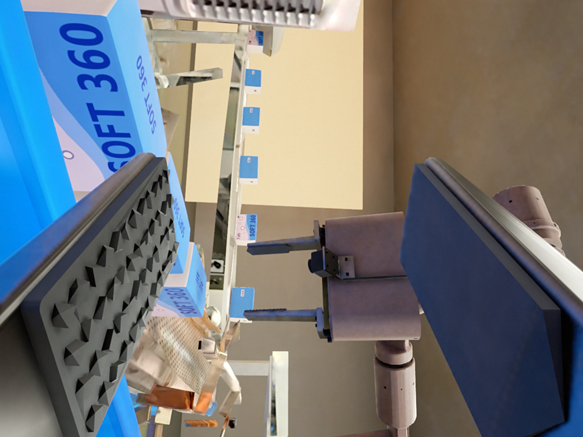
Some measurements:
Could you tell me how far apart pixel (387, 334) and the tissue pack located at (251, 176) really are? Tell me briefly.
About 1540 millimeters.

Depth reading at the tissue pack located at (251, 176)? Answer in a sentence.
The camera is 1905 millimeters from the tissue pack located at (251, 176).

What's the depth to pixel (517, 409)? Tell me briefly.
About 48 millimeters.

Give the 3D distance separating pixel (517, 409) and pixel (309, 310). Tell me briefly.
Approximately 413 millimeters.

